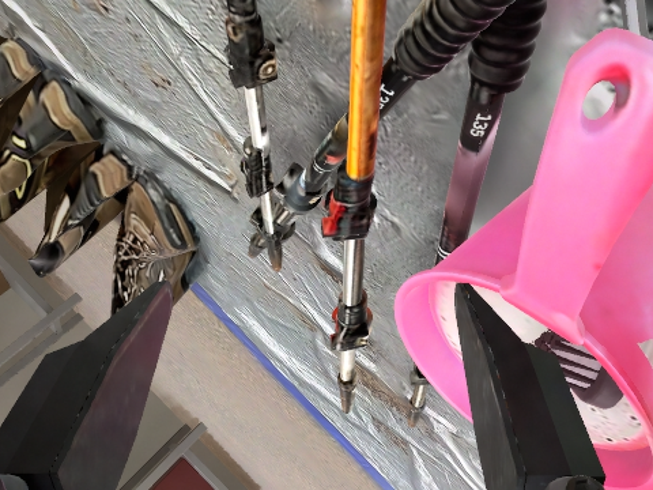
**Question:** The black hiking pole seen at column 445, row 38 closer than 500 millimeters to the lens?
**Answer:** yep

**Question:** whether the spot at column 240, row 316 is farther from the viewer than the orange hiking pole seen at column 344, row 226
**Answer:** yep

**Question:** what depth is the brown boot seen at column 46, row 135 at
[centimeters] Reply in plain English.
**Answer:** The estimated depth of the brown boot seen at column 46, row 135 from the camera is 79.1 centimeters.

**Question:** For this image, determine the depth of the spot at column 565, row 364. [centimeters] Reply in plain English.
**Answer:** The spot at column 565, row 364 sits 28.1 centimeters from the camera.

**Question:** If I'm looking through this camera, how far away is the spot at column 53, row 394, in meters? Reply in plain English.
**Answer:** From where the picture was taken, the spot at column 53, row 394 is about 0.106 meters away.

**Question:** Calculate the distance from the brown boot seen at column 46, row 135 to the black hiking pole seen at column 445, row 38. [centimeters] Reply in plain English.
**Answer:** distance from the brown boot seen at column 46, row 135 to the black hiking pole seen at column 445, row 38 is roughly 65.4 centimeters

